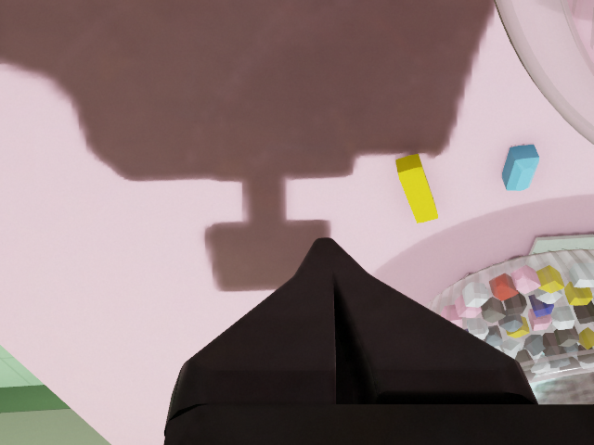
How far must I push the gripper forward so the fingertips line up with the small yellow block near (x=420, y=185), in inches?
1.6 inches
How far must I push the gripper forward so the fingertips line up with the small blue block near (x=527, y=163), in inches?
1.5 inches
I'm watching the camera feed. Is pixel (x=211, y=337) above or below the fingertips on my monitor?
below
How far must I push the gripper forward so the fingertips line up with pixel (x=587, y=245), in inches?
2.4 inches
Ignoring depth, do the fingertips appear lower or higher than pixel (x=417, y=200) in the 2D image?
lower
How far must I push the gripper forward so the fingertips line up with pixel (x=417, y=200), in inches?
1.7 inches
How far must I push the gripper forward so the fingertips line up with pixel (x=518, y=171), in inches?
1.5 inches
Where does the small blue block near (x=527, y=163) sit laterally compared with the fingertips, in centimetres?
right by 6.4 centimetres
